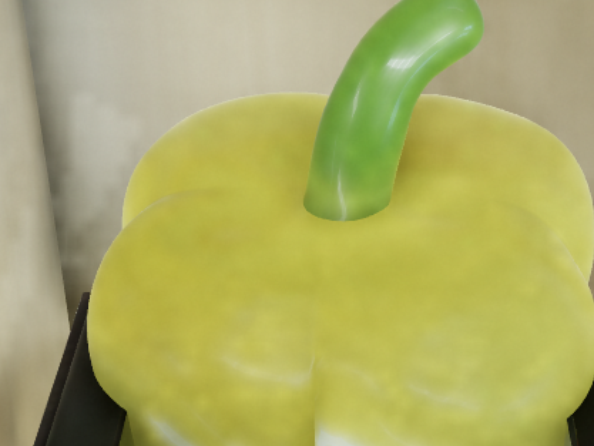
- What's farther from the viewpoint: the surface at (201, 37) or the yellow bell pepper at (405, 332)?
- The surface at (201, 37)
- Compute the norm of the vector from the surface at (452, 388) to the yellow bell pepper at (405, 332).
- Around 0.6 centimetres
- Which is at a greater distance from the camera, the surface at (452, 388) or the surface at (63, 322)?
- The surface at (63, 322)
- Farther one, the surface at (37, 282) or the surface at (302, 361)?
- The surface at (37, 282)
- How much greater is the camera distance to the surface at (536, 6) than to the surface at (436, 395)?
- Around 13.1 centimetres
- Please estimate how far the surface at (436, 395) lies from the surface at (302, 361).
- Around 1.1 centimetres
